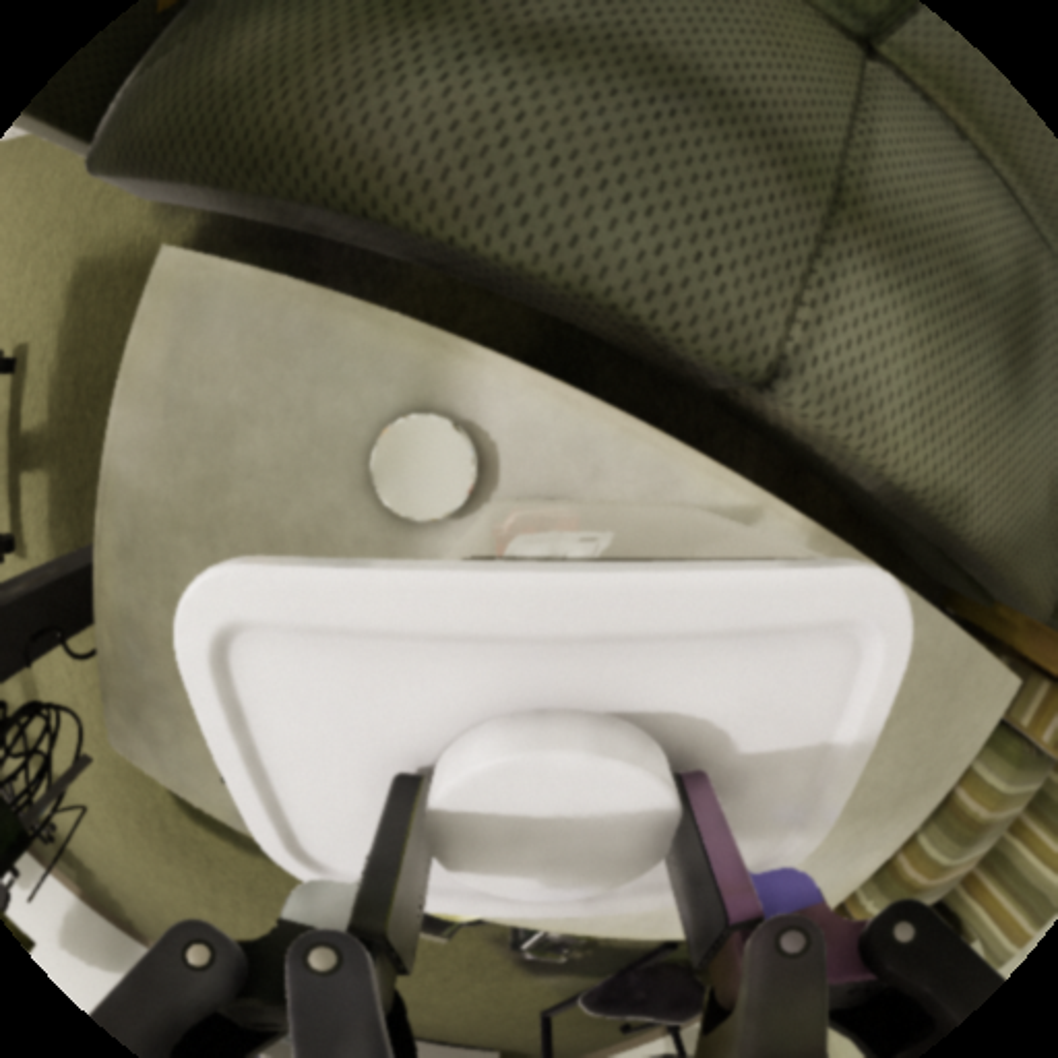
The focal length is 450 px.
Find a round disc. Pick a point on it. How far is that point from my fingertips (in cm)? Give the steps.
Where the fingertips would meet: at (551, 801), depth ≈ 8.5 cm
Round disc: at (410, 472), depth ≈ 25.8 cm
Forward = object depth − fingertip depth = 25.8 − 8.5 = 17.3 cm
Right of the fingertips ≈ -7.5 cm
Down from the fingertips ≈ -9.2 cm
Distance = √(forward² + right² + down²) = √(17.3² + (-7.5)² + (-9.2)²) = 21.0 cm
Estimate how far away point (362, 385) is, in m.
0.256
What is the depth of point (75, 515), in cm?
71.2
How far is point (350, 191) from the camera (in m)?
0.261
